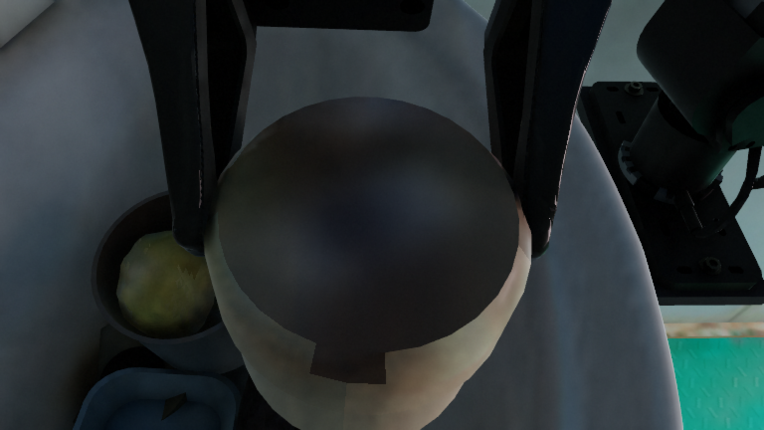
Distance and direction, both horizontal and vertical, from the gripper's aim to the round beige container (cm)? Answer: left by 0.7 centimetres, up by 3.0 centimetres
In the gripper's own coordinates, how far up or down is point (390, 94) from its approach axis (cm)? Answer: down by 2.1 centimetres
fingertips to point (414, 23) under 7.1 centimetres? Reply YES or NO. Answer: NO
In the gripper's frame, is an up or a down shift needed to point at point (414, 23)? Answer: up
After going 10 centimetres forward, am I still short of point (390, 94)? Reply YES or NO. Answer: YES
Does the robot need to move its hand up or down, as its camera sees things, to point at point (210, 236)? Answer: up
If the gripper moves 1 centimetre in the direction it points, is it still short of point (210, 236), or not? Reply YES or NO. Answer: YES
